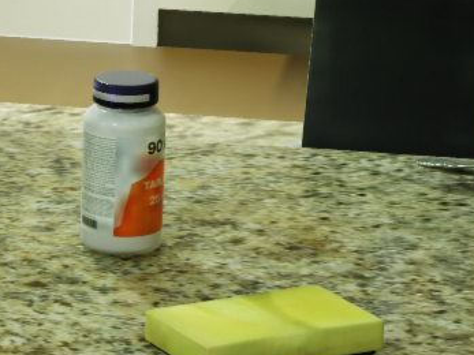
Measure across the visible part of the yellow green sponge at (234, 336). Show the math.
Real span ≈ 12.3 cm
Edges: (158, 348), (375, 315)
Apparent span = √((375 − 158)² + (348 − 315)²) = 219 px
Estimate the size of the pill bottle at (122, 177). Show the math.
Real span ≈ 9.0 cm
Edges: (120, 255), (125, 109)
Apparent span = √((125 − 120)² + (255 − 109)²) = 146 px
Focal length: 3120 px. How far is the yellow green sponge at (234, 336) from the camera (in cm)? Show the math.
Depth = focal length × real span / apparent span = 3120 × 12.3 / 219 = 175.2 cm
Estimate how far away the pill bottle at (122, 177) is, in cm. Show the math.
Depth = focal length × real span / apparent span = 3120 × 9.0 / 146 = 192.3 cm
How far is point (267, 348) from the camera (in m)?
1.690
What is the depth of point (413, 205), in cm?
200.3
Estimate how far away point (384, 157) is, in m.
2.109
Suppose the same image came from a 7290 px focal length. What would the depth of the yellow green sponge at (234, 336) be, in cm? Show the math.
Depth = focal length × real span / apparent span = 7290 × 12.3 / 219 = 409.4 cm
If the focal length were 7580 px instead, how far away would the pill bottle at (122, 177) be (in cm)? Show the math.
Depth = focal length × real span / apparent span = 7580 × 9.0 / 146 = 467.3 cm
